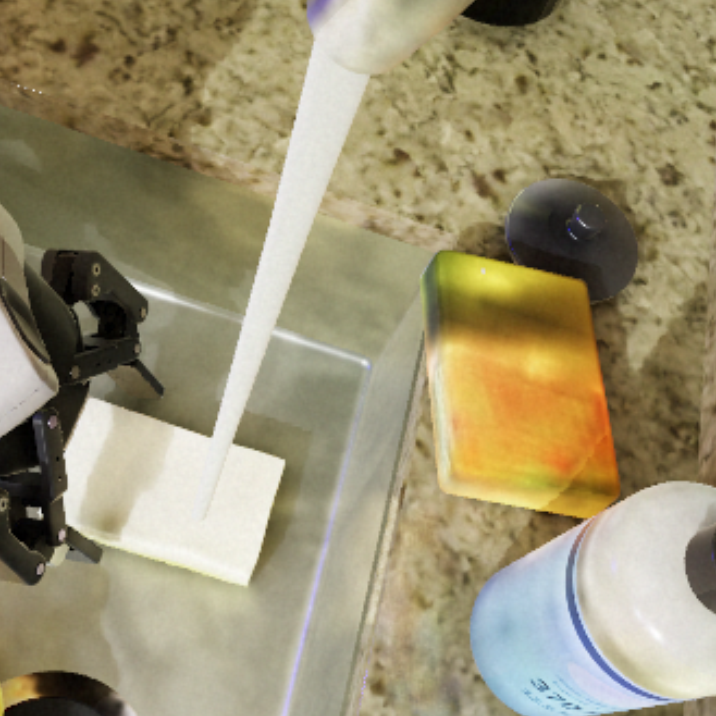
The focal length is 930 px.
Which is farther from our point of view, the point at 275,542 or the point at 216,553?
the point at 275,542

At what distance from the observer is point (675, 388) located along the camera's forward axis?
432mm

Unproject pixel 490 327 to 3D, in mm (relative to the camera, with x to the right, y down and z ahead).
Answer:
(56, -13, 389)

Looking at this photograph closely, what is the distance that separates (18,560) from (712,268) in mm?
354

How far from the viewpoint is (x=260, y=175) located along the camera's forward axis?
43.1 centimetres

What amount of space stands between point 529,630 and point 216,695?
23.1 centimetres

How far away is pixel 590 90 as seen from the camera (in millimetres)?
501

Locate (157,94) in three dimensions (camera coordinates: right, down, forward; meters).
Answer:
(-0.094, -0.123, 0.433)

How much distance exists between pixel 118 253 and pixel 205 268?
0.173ft

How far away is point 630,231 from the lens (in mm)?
454

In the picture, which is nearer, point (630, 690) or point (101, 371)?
point (630, 690)

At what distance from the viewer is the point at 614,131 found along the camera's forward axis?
1.615 ft

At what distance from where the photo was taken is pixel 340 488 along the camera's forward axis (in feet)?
1.749

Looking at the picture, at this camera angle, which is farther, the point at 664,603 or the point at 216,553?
the point at 216,553

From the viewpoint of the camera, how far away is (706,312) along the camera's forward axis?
455 millimetres

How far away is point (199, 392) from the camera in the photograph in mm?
540

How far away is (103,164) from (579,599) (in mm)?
315

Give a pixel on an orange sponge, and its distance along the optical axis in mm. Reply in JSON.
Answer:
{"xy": [553, 421], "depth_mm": 377}
